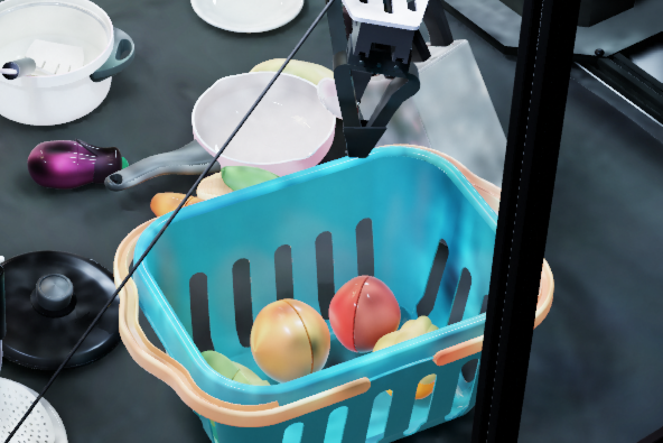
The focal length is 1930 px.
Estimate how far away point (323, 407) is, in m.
1.21
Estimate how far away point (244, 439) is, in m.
1.22
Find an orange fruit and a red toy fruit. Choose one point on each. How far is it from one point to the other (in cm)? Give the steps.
Orange fruit: at (286, 323), depth ~ 131.1 cm
Red toy fruit: at (366, 311), depth ~ 133.4 cm
Gap across the image ~ 5.7 cm
Depth gap = 133.4 - 131.1 = 2.3 cm
Total distance = sqrt(gap across the image**2 + depth gap**2) = sqrt(5.7**2 + 2.3**2) = 6.1 cm
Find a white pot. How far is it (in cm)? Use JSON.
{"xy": [75, 21], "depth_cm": 161.5}
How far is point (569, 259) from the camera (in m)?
1.45
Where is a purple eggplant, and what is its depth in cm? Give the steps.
Pixel: (80, 167)
Edges: (26, 167), (126, 161)
Span in pixels = sqrt((126 - 26)**2 + (167 - 161)**2) = 100 px
Physical span ~ 7.7 cm
Depth = focal length * physical span / span in pixels = 1930 * 7.7 / 100 = 148.6 cm
